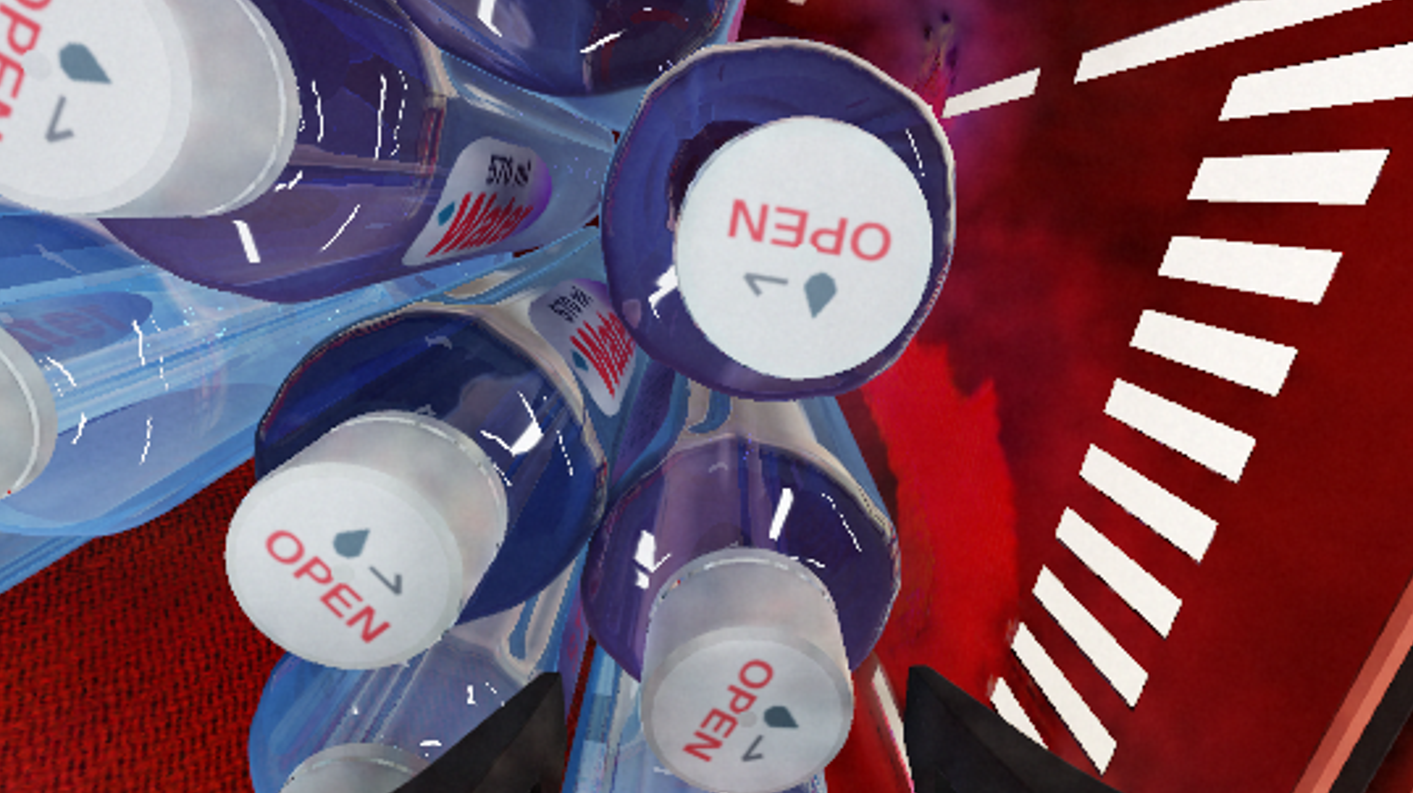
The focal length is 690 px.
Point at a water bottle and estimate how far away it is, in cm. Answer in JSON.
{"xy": [736, 245], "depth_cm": 8.2}
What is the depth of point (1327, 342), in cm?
9.6
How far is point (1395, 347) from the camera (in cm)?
8.7
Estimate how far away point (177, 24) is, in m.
0.073
